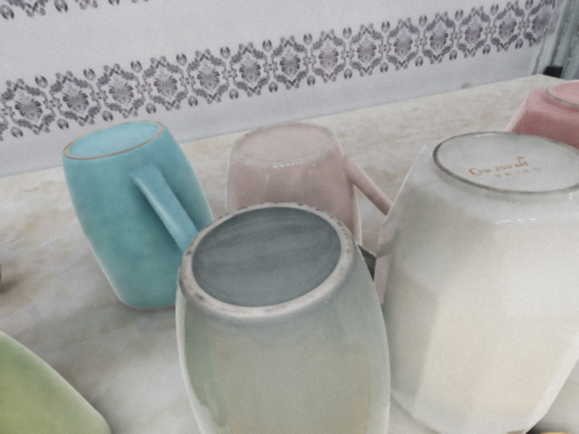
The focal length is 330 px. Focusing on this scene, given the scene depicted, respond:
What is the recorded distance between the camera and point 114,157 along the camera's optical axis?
17.3cm

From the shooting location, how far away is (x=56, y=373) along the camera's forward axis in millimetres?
138

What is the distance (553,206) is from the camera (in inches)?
3.57

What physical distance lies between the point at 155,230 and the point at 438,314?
152 mm

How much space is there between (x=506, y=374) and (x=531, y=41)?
0.647m

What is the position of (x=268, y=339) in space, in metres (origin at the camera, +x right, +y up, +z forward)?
(-0.005, -0.030, 0.081)

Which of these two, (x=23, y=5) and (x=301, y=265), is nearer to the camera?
(x=301, y=265)

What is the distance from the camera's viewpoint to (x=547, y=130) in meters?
0.143

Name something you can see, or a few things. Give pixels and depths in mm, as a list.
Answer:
- light blue mug (164, 203): 178 mm

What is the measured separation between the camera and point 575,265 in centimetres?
9.3

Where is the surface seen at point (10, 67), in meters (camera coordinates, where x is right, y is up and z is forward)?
(-0.347, 0.186, 0.414)

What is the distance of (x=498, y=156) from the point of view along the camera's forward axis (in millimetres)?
118

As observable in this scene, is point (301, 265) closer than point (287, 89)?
Yes

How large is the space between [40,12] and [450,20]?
553 millimetres

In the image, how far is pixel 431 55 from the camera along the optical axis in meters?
0.528

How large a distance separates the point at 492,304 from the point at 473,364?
0.029 m

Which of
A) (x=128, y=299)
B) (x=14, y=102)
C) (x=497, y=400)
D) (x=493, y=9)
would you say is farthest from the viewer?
(x=493, y=9)

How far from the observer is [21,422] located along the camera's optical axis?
0.350 feet
